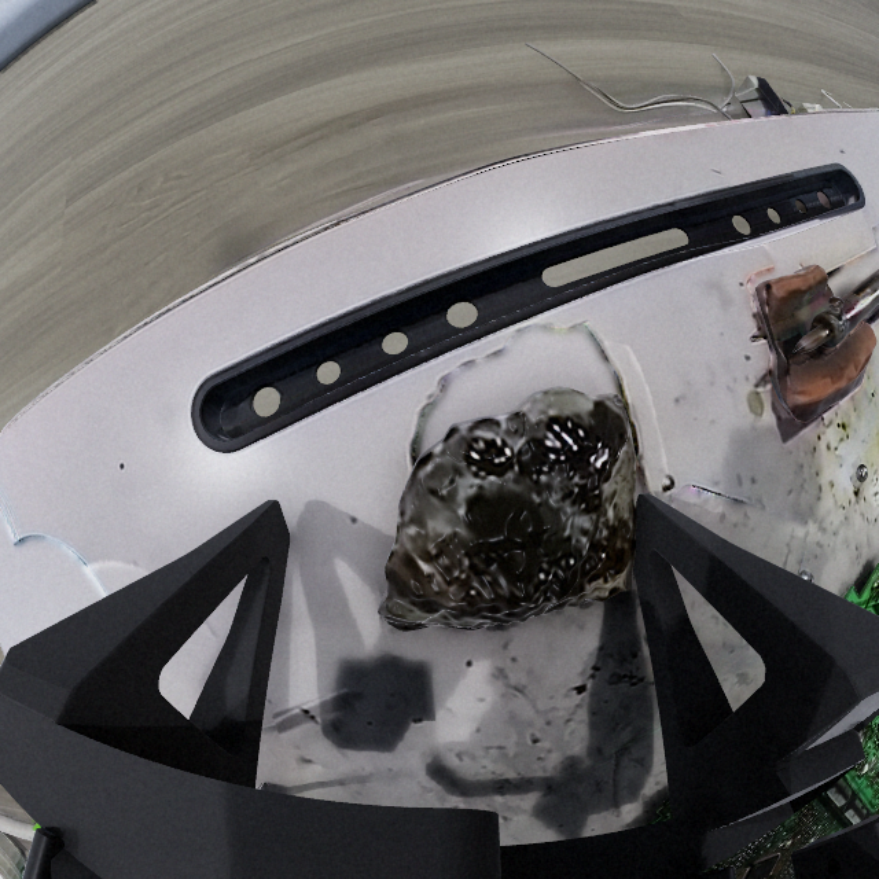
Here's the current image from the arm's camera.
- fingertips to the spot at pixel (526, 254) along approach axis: 0.050 metres
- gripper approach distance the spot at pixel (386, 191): 0.369 metres
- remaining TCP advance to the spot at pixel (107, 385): 0.030 metres
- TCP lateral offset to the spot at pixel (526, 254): right 0.019 metres
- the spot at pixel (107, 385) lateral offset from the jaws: left 0.117 metres
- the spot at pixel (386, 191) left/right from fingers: left 0.060 metres
